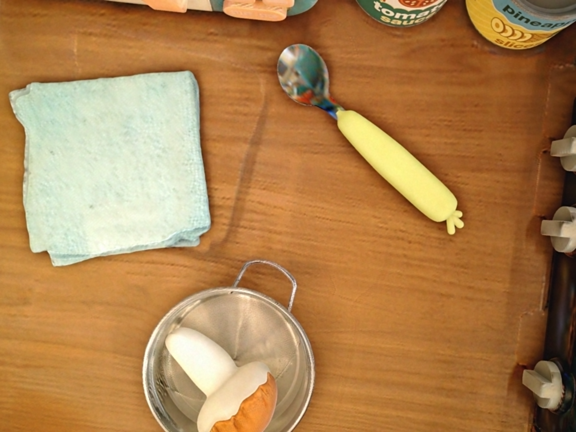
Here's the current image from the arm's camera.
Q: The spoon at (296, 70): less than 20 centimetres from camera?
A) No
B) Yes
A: A)
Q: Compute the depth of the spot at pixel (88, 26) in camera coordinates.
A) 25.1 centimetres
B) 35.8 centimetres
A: B)
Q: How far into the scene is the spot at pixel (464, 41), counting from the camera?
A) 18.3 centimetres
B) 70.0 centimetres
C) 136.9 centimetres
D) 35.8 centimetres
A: D)
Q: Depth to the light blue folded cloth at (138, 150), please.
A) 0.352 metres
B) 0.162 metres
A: A)
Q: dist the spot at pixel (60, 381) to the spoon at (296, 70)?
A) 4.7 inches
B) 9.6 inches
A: B)
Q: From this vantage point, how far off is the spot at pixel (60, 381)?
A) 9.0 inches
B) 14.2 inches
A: B)
